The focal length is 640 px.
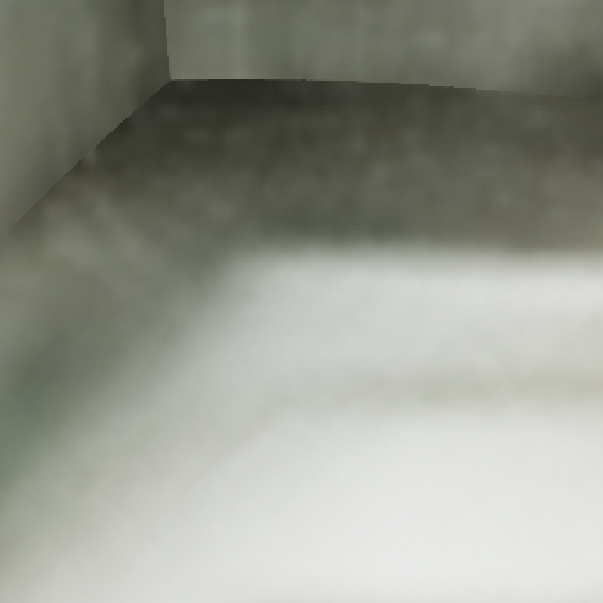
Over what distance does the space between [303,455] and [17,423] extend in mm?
63

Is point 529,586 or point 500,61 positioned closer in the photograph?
point 529,586

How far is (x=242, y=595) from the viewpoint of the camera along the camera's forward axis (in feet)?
0.318

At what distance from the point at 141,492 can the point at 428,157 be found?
174 mm

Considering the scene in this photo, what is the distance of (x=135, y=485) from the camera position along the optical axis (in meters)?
0.116

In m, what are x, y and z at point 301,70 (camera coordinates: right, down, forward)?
(0.000, -0.124, 0.327)

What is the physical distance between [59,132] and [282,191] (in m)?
0.092

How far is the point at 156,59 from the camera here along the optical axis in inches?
12.44

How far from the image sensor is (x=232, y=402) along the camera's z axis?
0.134 m

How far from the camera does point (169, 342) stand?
0.151 metres

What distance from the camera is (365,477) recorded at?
0.384 ft

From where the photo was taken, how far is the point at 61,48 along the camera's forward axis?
0.219 meters

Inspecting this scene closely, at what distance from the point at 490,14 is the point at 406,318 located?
215 mm

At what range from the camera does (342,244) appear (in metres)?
0.187

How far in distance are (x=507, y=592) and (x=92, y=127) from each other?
235mm

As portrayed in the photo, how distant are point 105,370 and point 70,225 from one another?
0.078 meters

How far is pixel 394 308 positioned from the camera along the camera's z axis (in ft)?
0.527

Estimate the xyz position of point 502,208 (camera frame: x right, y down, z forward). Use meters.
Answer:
(0.067, -0.031, 0.205)

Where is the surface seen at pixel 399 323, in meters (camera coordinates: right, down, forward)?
(0.024, 0.005, 0.156)
